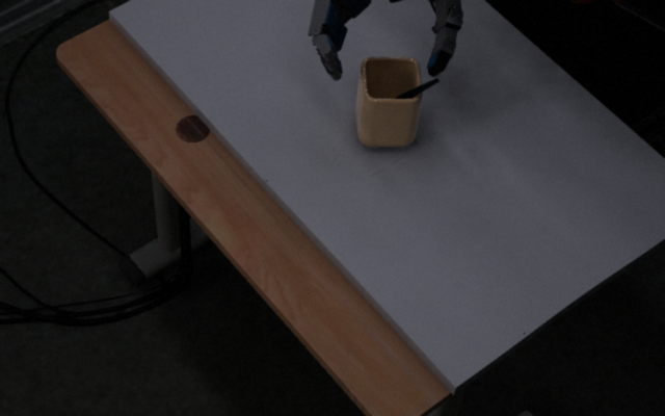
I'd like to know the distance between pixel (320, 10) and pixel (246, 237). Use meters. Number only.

0.33

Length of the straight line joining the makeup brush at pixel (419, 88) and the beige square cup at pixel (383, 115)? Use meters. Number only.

0.07

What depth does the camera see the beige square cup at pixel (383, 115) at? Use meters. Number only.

1.81

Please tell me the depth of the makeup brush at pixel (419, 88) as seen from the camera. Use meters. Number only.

1.77

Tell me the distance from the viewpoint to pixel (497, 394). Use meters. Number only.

2.41

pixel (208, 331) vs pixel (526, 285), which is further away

pixel (208, 331)

